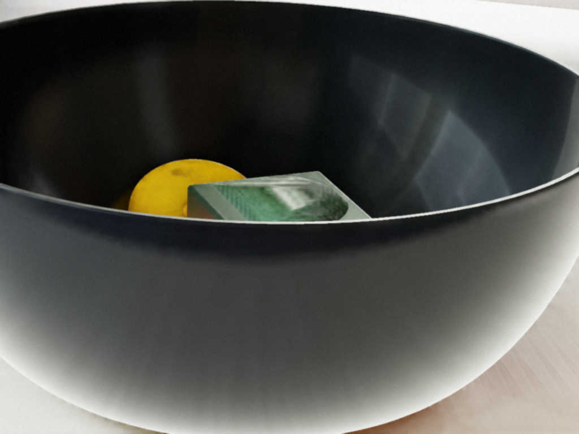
Between pixel <111, 398> and pixel <299, 161>, the one that comes first in depth is pixel <111, 398>.
A string stretched from pixel <30, 64> to pixel <298, 5> would measure 76 mm.
Relative to the camera, pixel <245, 422> sits at a depth of 445 mm.
In camera coordinates, pixel <298, 5> has a depth of 567 mm.
